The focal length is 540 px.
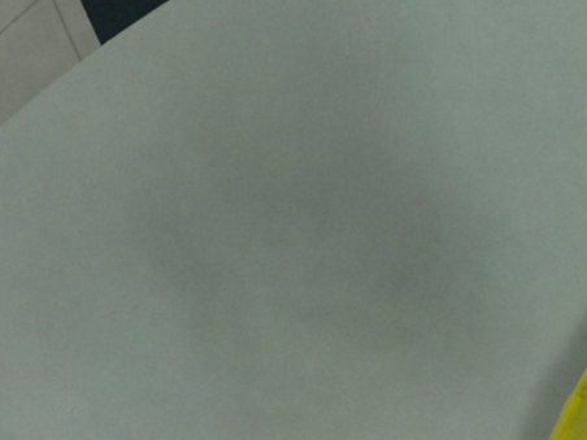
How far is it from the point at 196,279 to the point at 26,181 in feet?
0.35

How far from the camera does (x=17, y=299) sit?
0.898 ft

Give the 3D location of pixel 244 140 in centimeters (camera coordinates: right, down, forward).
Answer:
(-2.1, -3.5, 23.2)

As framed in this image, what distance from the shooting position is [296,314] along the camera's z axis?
9.69 inches

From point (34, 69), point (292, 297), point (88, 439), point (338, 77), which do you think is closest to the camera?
point (338, 77)

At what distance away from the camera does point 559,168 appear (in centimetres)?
21.0

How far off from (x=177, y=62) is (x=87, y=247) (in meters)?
0.10

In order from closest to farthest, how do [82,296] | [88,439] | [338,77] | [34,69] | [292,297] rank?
[338,77] < [292,297] < [82,296] < [88,439] < [34,69]

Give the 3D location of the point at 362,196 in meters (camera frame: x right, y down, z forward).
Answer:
(0.030, -0.010, 0.228)

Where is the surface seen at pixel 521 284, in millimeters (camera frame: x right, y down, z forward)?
(102, 28, 224)

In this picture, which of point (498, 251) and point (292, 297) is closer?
point (498, 251)

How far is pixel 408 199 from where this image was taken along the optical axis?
0.23 meters

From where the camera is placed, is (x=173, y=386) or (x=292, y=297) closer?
(x=292, y=297)

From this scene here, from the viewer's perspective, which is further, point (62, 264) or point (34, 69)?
point (34, 69)

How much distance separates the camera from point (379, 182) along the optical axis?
226mm

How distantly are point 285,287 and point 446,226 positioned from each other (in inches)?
3.05

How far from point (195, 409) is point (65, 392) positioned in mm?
83

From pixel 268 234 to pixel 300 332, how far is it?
49 mm

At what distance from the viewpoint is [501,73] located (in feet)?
0.68

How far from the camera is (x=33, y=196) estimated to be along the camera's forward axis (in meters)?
0.26

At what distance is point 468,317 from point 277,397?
0.337 feet

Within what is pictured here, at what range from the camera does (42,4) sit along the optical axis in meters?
1.00

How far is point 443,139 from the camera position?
21.7 centimetres
